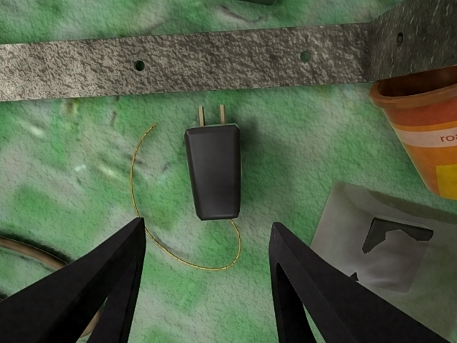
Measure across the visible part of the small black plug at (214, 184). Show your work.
Real size: about 4.3 cm
Edges: (211, 125), (217, 220)
Apparent size = sqrt((217 - 211)^2 + (220 - 125)^2) = 95 px
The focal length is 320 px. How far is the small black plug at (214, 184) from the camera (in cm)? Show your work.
Distance from the camera = focal length * real size / apparent size = 320 * 4.3 / 95 = 14.5 cm
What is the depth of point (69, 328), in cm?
6.1
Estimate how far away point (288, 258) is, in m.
0.094
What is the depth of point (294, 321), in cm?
9.9
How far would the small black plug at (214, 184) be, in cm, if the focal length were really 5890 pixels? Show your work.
Distance from the camera = focal length * real size / apparent size = 5890 * 4.3 / 95 = 266.6 cm
